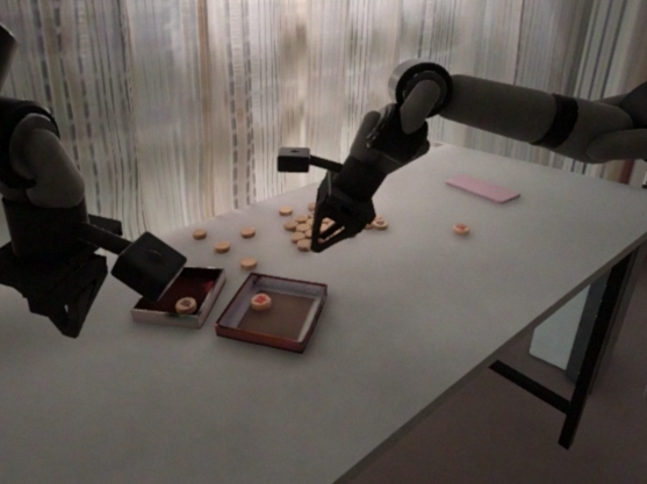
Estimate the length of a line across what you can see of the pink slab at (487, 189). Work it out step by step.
Physical span ~ 13.6 cm
Edge pixels: (451, 177), (513, 199)
Span in pixels = sqrt((513 - 451)**2 + (199 - 177)**2) = 66 px
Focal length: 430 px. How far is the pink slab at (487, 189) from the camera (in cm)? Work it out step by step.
Depth = focal length * physical span / span in pixels = 430 * 13.6 / 66 = 88.6 cm
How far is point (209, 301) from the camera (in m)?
0.590
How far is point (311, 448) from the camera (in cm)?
40.2
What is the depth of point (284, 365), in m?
0.496
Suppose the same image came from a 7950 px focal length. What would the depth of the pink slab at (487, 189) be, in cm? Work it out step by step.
Depth = focal length * physical span / span in pixels = 7950 * 13.6 / 66 = 1638.2 cm
